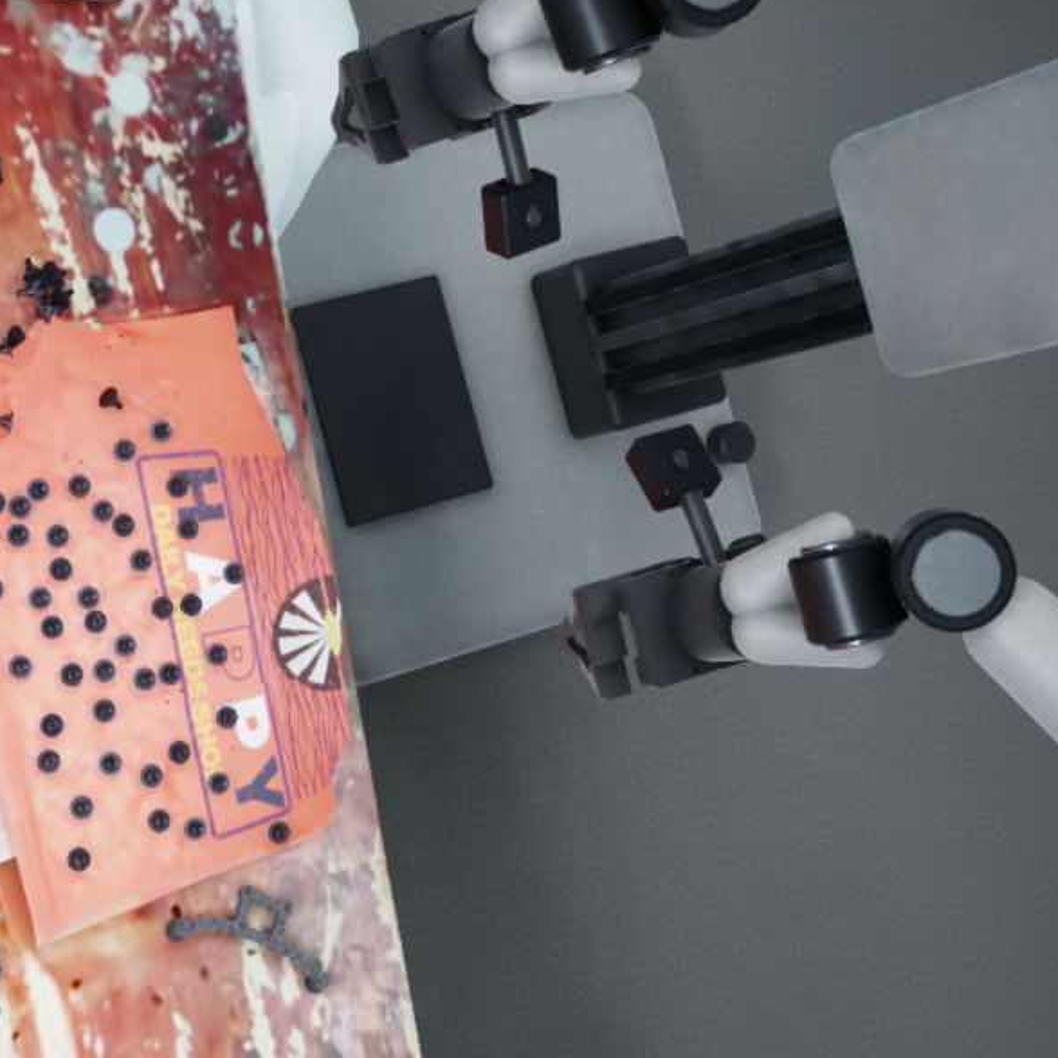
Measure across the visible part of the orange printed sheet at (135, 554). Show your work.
True size ≈ 34.4 cm
Edge pixels: (80, 322), (212, 875)
Apparent size = √((212 - 80)² + (875 - 322)²) = 569 px
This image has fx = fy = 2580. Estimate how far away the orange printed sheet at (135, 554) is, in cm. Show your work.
Depth = focal length · true size / apparent size = 2580 · 34.4 / 569 = 156.0 cm
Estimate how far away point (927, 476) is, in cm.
277.1
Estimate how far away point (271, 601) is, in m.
1.596
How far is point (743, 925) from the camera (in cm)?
259.1
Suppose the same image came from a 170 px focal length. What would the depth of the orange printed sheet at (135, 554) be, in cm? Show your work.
Depth = focal length · true size / apparent size = 170 · 34.4 / 569 = 10.3 cm
